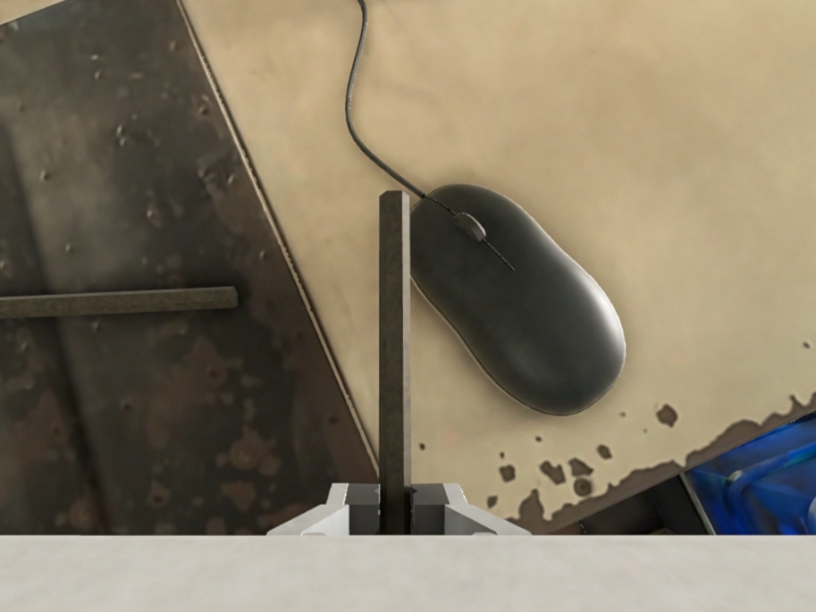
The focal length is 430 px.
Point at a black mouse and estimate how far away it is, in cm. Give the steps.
Pixel: (537, 317)
Edges: (415, 203), (605, 393)
Size in the image = √((605 − 415)² + (393 − 203)²) = 269 px
Actual size ≈ 11.8 cm
Depth = focal length × actual size / size in the image = 430 × 11.8 / 269 = 18.9 cm
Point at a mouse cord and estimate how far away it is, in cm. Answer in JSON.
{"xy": [356, 63], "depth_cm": 22.6}
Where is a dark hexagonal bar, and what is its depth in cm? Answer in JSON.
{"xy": [399, 500], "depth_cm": 13.0}
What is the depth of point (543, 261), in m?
0.180
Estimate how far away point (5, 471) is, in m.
0.196
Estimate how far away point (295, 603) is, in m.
0.064
